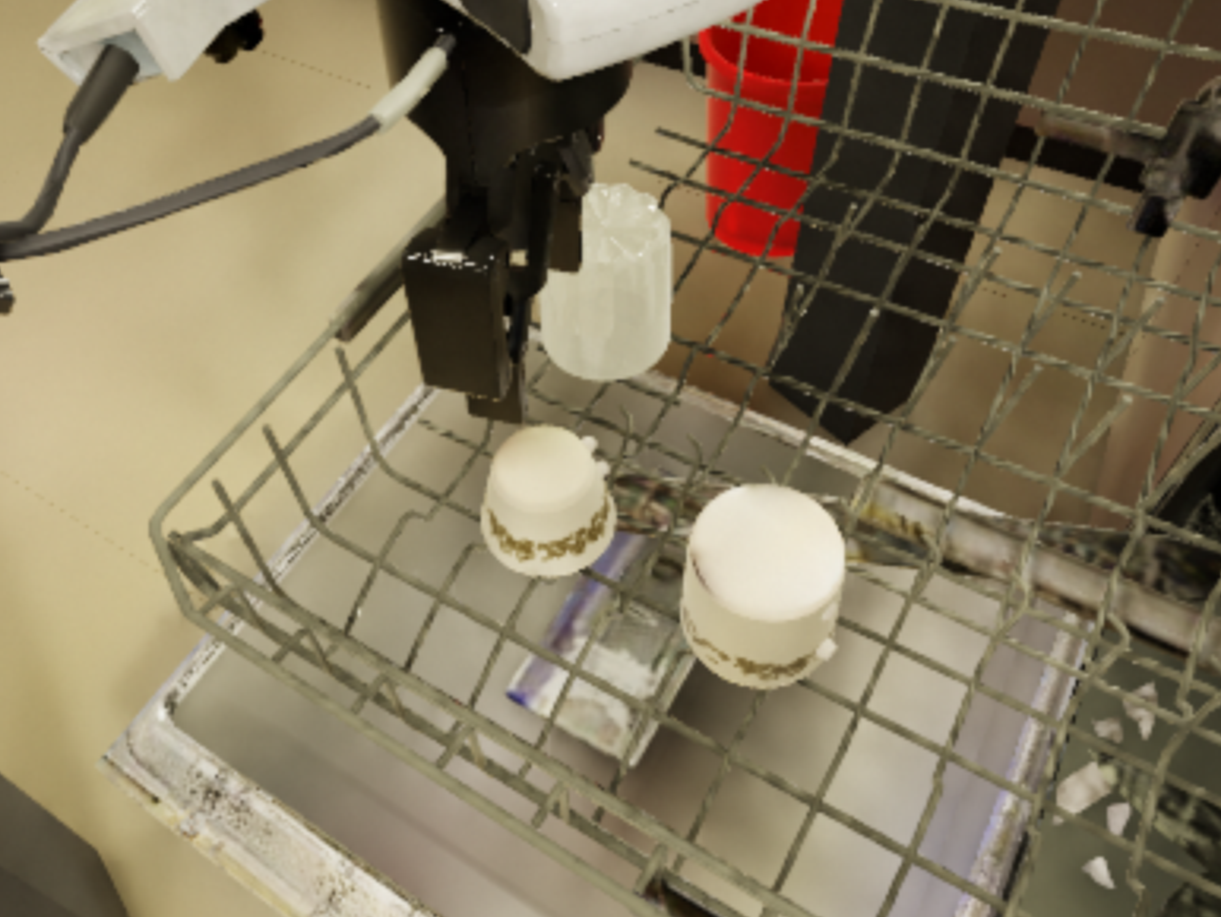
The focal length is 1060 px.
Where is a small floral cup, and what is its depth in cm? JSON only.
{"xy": [741, 618], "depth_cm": 41.6}
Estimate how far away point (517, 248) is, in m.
0.347
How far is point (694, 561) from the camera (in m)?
0.427
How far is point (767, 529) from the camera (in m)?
0.429
